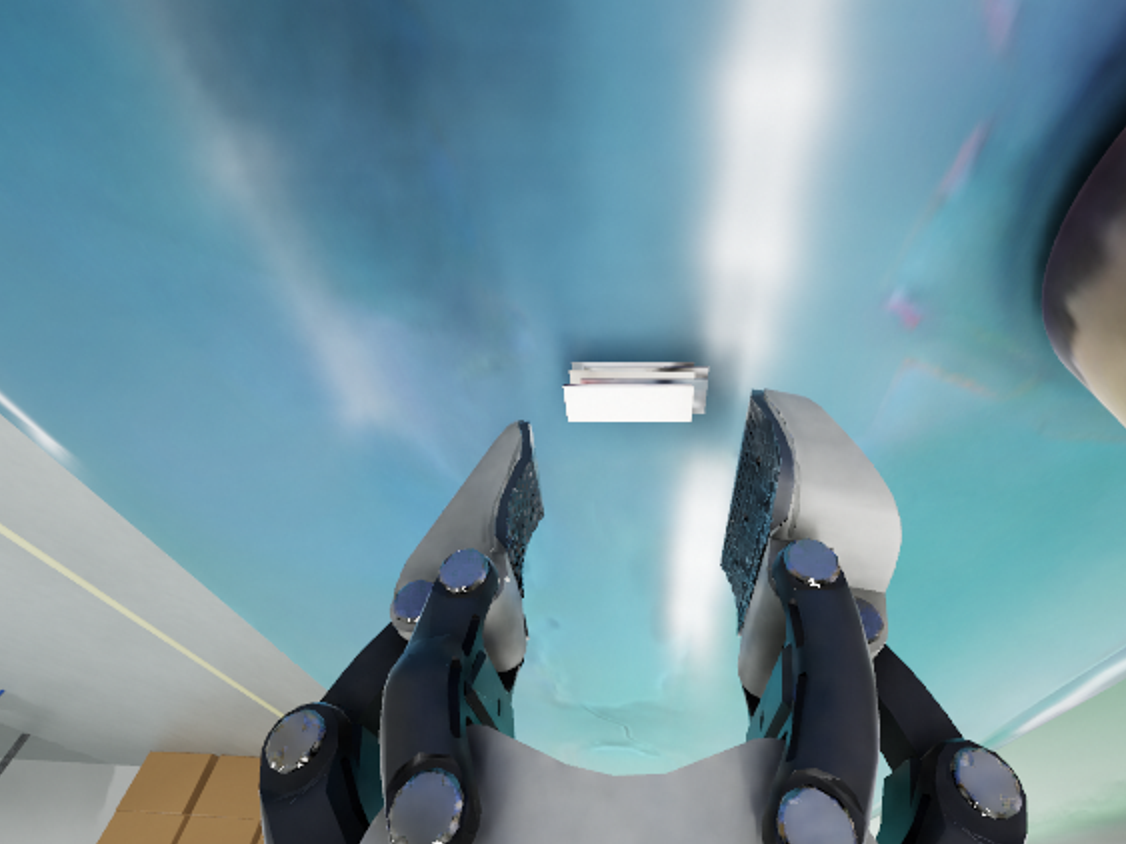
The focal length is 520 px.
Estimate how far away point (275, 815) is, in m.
0.067
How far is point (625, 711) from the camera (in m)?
0.352
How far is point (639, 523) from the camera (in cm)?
19.7
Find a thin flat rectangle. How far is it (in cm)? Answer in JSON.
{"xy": [589, 399], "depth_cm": 13.6}
